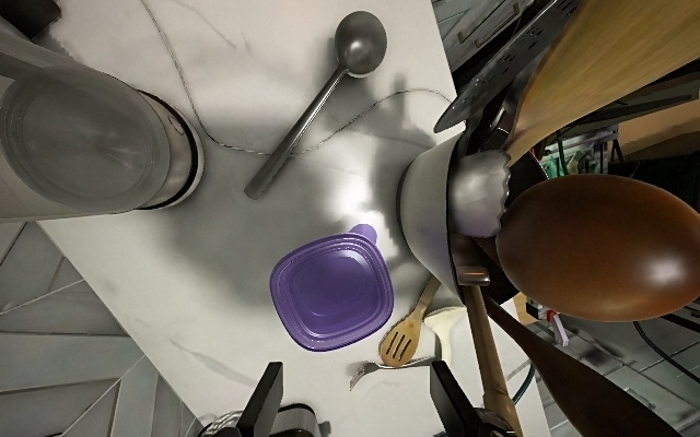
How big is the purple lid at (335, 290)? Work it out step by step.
Physical size ≈ 16.8 cm
Endpoints: (276, 312), (389, 272)
Size in pixels = sqrt((389 - 276)^2 + (312 - 272)^2) = 120 px
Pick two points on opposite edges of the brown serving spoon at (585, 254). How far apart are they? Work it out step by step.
Physical size ≈ 7.3 cm
Endpoints: (585, 173), (585, 318)
Size in pixels = 318 - 173 = 145 px
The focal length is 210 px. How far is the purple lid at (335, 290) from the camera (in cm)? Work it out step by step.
Depth = focal length * physical size / size in pixels = 210 * 16.8 / 120 = 29.4 cm
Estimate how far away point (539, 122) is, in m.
0.116
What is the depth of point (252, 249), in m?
0.332
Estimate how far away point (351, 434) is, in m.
0.425
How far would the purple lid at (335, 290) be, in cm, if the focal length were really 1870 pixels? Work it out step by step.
Depth = focal length * physical size / size in pixels = 1870 * 16.8 / 120 = 261.8 cm
